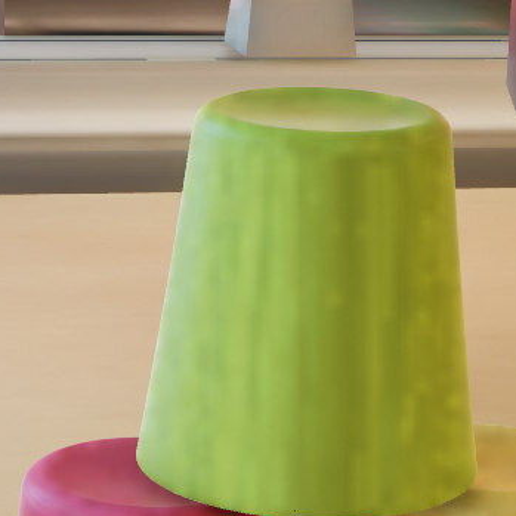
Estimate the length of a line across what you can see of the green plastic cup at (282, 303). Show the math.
Physical size: about 6.4 cm
Opposite edges: (164, 303), (462, 303)
Size in the image = 462 - 164 = 298 px
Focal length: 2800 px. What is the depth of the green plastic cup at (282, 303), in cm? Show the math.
Depth = focal length * physical size / size in the image = 2800 * 6.4 / 298 = 60.1 cm
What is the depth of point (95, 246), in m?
1.13
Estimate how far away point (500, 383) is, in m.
0.97
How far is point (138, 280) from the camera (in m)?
1.08
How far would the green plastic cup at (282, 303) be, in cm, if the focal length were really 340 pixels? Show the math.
Depth = focal length * physical size / size in the image = 340 * 6.4 / 298 = 7.3 cm
